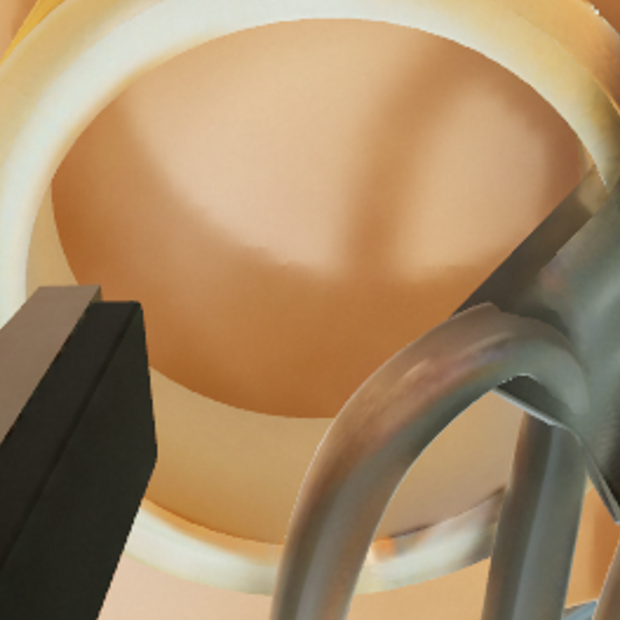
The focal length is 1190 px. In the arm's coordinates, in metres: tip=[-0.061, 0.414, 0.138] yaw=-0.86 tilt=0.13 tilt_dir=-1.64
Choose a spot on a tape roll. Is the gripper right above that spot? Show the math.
Tape roll: at (97, 36)
Where the gripper would land: (333, 33)
Offset right in the image ~ -0.025 m
Offset up in the image ~ 0.009 m
Image right, in the arm's axes = (cos(yaw), sin(yaw)) = (cos(-0.86), sin(-0.86)) = (0.652, -0.758)
Image up, in the arm's axes = (-sin(yaw), cos(yaw)) = (0.758, 0.652)
Move = offset right * image right + offset up * image up = -0.025 * (0.652, -0.758) + 0.009 * (0.758, 0.652) = (-0.009, 0.025) m
Goal = tip + move = (-0.061, 0.414) + (-0.009, 0.025) = (-0.070, 0.439) m
Distance to move = sqrt((-0.009)**2 + 0.025**2) = 0.027 m
Lined up (within 0.02 m)? 0.027 >= 0.02, so no
